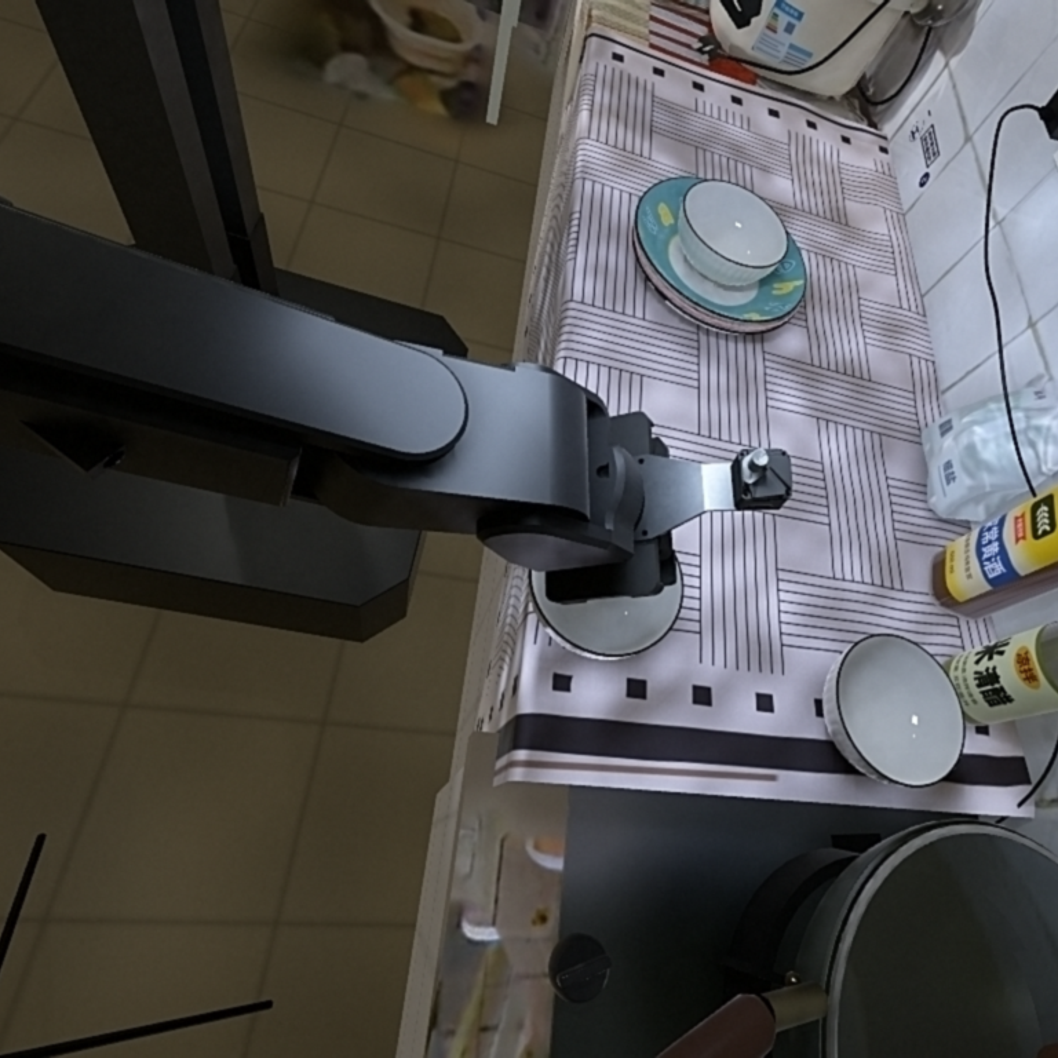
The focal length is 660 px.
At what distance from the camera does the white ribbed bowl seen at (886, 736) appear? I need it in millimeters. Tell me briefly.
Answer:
552 mm or so.
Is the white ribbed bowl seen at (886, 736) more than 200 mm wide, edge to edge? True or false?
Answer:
False.
